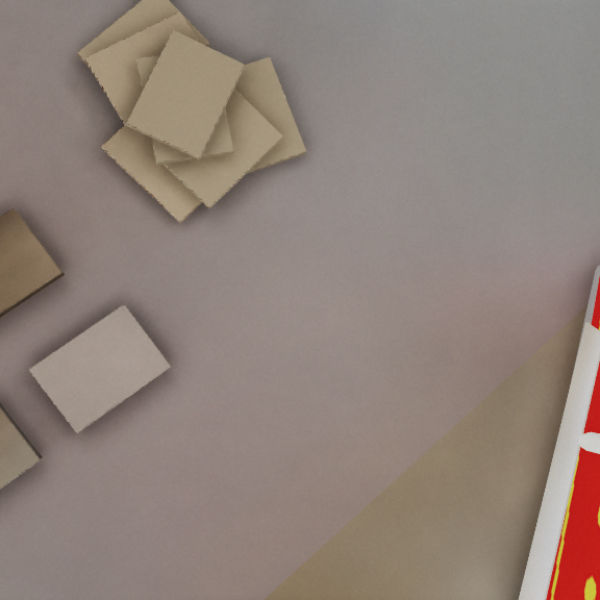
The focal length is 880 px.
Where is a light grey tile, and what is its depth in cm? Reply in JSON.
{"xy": [121, 340], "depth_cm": 42.2}
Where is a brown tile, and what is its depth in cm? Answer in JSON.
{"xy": [9, 252], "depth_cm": 41.4}
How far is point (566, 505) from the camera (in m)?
0.440
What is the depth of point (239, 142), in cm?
44.2
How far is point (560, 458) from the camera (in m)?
0.460
